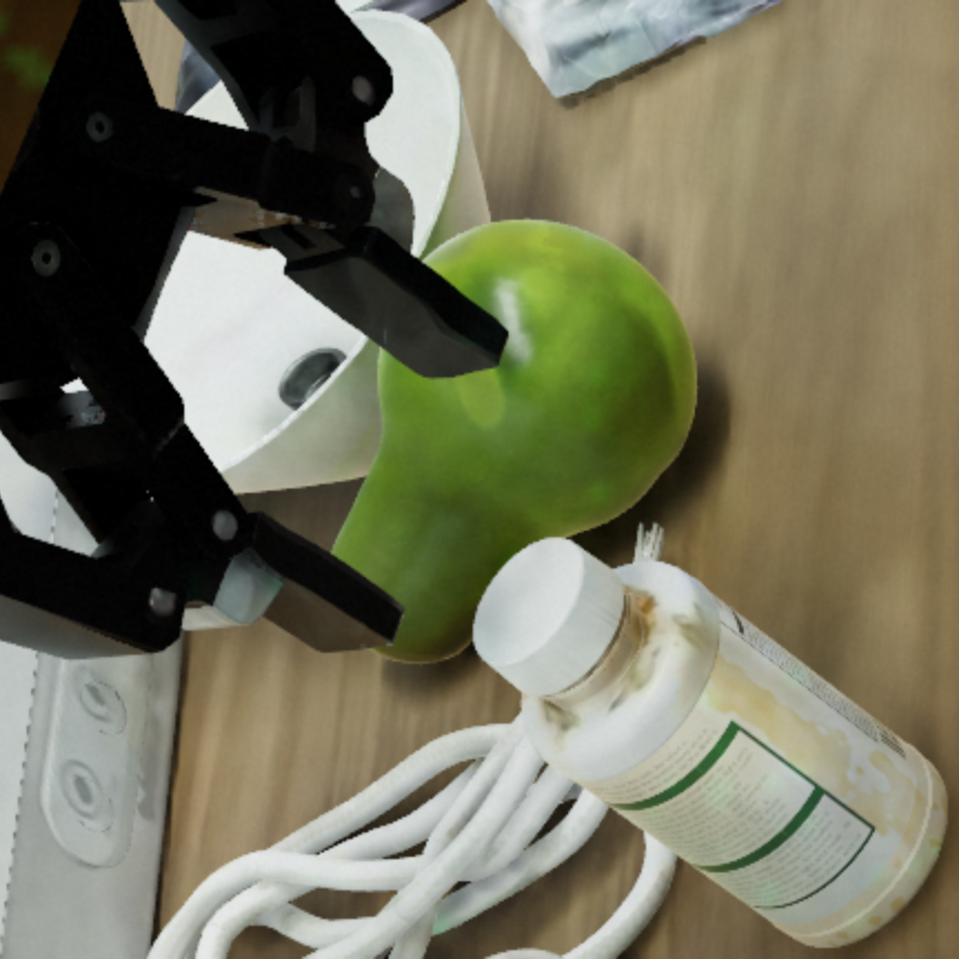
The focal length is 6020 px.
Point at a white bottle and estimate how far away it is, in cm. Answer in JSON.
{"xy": [647, 718], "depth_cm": 106.7}
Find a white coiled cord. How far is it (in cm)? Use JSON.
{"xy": [465, 826], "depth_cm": 117.9}
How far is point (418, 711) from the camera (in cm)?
124.9
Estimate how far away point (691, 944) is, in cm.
114.6
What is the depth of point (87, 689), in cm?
128.4
